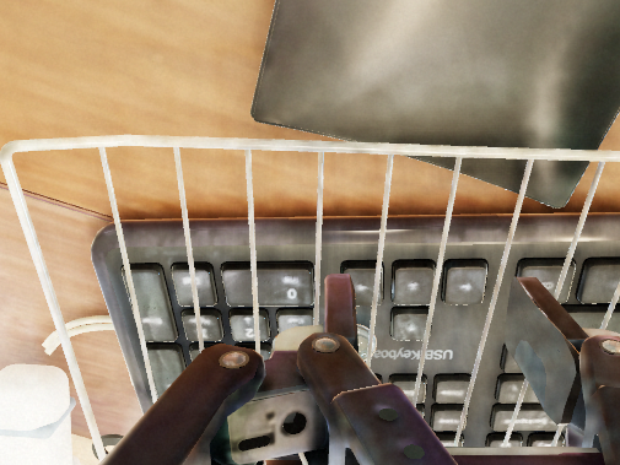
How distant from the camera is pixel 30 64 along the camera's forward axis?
0.193 metres

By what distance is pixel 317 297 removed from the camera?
0.202 meters

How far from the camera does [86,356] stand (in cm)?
28.5

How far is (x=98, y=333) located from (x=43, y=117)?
0.360ft

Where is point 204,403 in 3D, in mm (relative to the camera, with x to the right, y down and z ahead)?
(-18, 29, 104)

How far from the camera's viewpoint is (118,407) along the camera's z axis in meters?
0.311

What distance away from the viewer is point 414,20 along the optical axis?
0.162 meters

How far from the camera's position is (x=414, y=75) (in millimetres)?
169

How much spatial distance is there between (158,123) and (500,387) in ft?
0.567

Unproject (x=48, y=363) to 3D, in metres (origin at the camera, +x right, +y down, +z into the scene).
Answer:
(-0.125, 0.063, 0.290)

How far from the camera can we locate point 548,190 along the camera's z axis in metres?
0.177

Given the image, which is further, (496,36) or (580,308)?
(580,308)

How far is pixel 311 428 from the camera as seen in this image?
121 millimetres

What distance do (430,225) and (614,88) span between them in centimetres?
7.5

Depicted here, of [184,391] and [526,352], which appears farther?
[526,352]

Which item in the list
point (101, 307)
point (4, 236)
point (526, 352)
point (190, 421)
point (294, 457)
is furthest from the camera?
point (294, 457)

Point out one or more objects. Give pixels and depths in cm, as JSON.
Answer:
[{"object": "metal wire rack", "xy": [569, 155], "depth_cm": 16.4}]
